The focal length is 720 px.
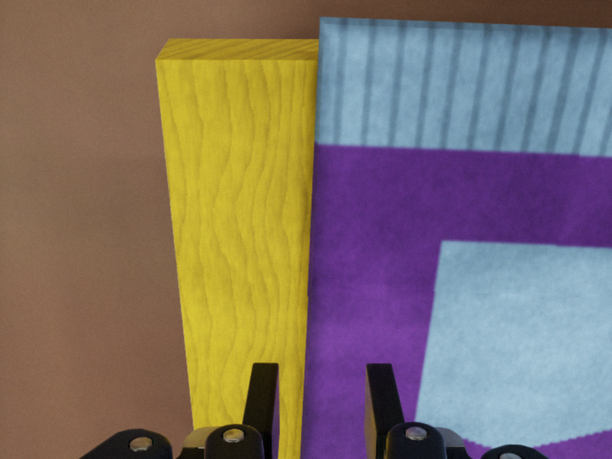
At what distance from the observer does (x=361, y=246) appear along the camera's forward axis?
0.672 ft

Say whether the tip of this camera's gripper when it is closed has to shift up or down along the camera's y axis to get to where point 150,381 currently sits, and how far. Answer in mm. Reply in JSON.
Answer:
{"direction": "down", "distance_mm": 26}

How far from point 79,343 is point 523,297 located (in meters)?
0.20

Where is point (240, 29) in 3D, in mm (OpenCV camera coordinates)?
(-23, -71, 254)

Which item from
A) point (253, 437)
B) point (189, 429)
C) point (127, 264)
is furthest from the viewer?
point (189, 429)

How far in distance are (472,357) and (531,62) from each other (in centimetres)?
9.4

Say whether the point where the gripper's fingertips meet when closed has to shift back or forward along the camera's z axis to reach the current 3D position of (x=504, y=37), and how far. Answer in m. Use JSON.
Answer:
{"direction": "back", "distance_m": 0.019}

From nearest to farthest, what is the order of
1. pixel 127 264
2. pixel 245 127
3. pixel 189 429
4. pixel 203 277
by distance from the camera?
1. pixel 245 127
2. pixel 203 277
3. pixel 127 264
4. pixel 189 429

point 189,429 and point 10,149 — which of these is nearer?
point 10,149

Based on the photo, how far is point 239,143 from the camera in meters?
0.20

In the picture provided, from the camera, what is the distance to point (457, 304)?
21.4 cm

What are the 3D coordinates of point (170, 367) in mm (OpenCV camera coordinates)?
(-63, 64, 332)

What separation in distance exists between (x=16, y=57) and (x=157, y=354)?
0.14 m

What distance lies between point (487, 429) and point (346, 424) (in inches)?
1.85

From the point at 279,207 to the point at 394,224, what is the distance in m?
0.03

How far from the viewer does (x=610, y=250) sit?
0.671 feet

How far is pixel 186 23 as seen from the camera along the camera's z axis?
0.25 m

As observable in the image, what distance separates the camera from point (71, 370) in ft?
1.09

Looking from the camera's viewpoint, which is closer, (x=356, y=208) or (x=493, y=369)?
(x=356, y=208)

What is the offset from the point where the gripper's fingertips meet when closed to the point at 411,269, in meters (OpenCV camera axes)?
(0.027, -0.033, 0.015)

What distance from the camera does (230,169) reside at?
0.651ft

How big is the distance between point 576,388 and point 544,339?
0.02 meters

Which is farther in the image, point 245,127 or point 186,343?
point 186,343

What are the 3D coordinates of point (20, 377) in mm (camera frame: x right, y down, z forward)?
(-133, 69, 336)

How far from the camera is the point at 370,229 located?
0.20 metres

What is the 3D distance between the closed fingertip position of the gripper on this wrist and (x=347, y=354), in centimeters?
3.2

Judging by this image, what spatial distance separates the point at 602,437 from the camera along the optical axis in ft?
0.79
